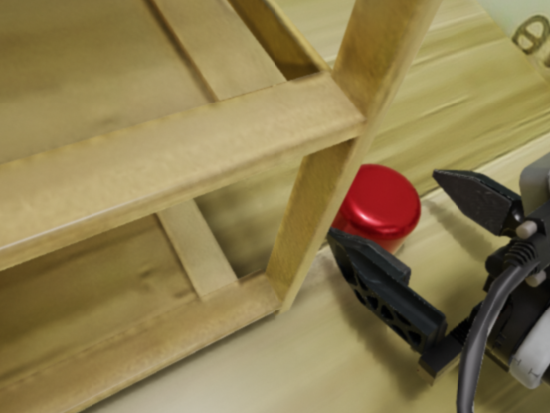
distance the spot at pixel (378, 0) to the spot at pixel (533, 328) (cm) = 15.1
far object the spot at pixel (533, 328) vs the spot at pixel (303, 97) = spot at pixel (533, 328)
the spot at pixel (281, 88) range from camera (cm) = 13.7
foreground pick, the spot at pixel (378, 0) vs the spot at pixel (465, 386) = spot at pixel (378, 0)
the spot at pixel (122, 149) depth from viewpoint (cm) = 11.6
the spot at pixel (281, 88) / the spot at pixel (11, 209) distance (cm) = 7.6
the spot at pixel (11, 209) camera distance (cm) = 10.3
